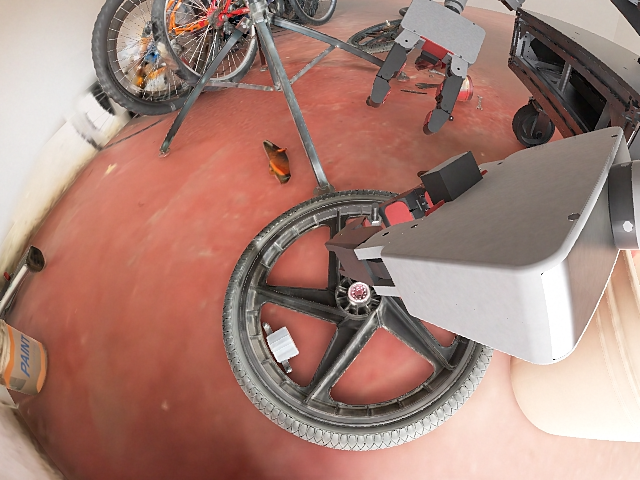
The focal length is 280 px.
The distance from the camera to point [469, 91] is 77.2 centimetres.
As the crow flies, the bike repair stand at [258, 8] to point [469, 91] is 72.3 centimetres.
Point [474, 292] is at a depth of 9.6 centimetres.
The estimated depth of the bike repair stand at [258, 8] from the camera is 62.6 centimetres.
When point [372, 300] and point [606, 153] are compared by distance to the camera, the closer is point [606, 153].
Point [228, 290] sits 49.8 centimetres from the camera.
